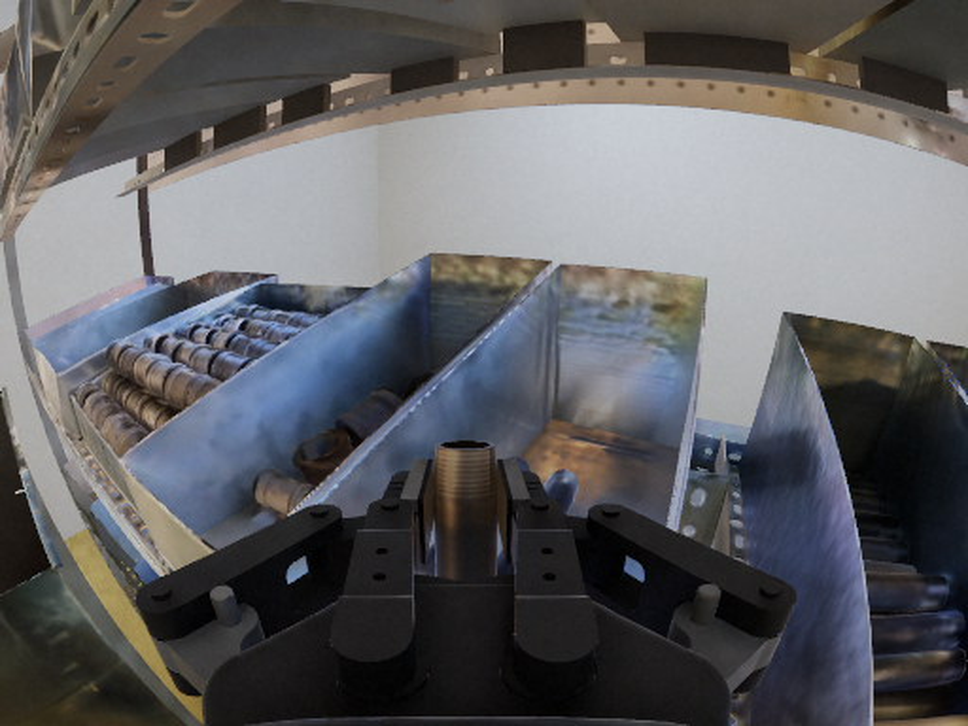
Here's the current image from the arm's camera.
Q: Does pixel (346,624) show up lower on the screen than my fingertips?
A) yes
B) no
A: A
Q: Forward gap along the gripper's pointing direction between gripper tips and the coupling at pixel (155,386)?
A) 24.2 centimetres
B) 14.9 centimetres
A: B
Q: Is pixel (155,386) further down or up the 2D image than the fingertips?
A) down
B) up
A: B
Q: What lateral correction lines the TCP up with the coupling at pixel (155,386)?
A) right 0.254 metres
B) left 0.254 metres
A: B
